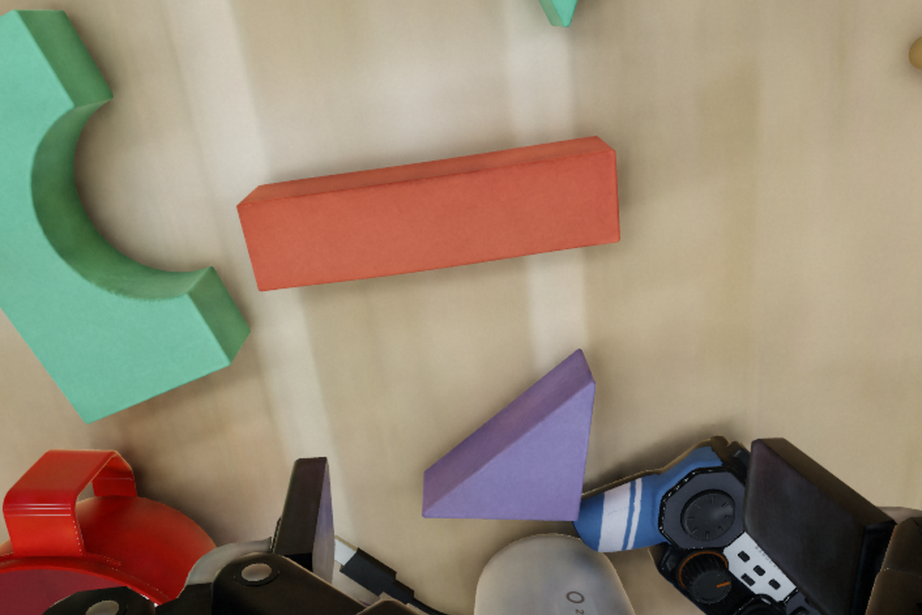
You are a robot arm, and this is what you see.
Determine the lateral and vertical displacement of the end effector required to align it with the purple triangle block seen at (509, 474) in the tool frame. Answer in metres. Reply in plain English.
The sideways and vertical offset from the gripper's axis to the purple triangle block seen at (509, 474) is 0.025 meters to the right and 0.083 meters down.

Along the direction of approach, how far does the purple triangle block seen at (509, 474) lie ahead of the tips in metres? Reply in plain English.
Ignoring sideways offset, the purple triangle block seen at (509, 474) is ahead of the fingertips along the approach axis by 0.162 meters.

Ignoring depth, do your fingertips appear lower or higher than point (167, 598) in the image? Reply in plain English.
The fingertips are higher in the image.

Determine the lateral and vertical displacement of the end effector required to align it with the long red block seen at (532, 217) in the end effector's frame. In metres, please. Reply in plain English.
The in-plane displacement from the gripper axis to the long red block seen at (532, 217) amounts to 0.028 meters to the right and 0.036 meters up.

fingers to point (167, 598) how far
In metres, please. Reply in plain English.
Right now, point (167, 598) is 0.229 meters from the gripper tips.

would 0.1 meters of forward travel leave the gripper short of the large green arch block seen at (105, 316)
yes

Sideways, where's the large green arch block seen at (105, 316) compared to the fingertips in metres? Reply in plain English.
For the fingers to line up with the large green arch block seen at (105, 316), the hand should shift 0.146 meters to the left.

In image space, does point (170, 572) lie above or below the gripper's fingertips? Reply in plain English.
In the frame, point (170, 572) is below the gripper's fingertips.

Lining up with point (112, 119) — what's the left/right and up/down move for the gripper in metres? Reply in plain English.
To line the gripper up with point (112, 119), it should move 0.142 meters to the left and 0.073 meters up.

